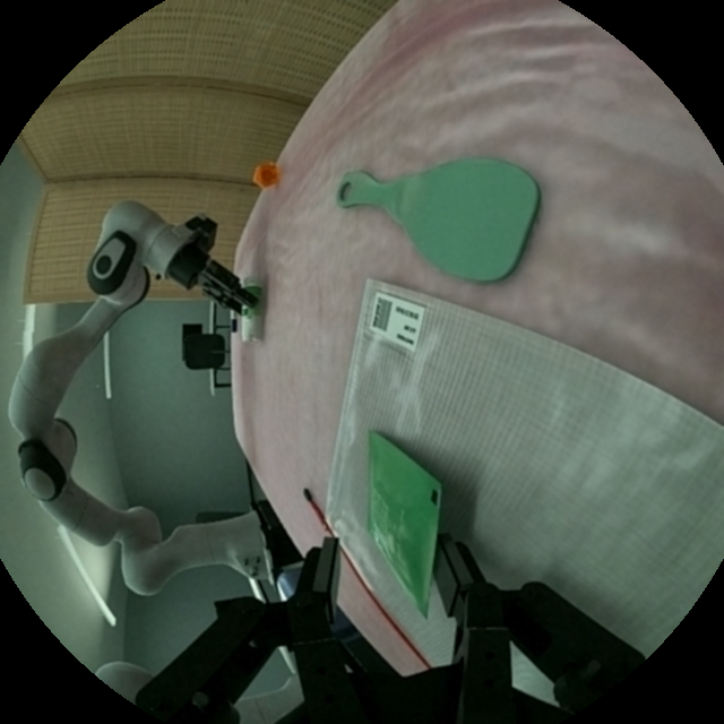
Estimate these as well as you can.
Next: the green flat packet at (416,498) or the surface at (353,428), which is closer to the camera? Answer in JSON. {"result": "green flat packet at (416,498)"}
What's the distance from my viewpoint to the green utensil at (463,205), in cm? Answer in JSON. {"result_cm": 11.3}
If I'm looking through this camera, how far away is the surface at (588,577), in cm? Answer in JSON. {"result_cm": 6.1}
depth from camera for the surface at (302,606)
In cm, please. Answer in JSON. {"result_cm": 6.5}
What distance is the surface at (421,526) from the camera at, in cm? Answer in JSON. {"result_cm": 10.9}
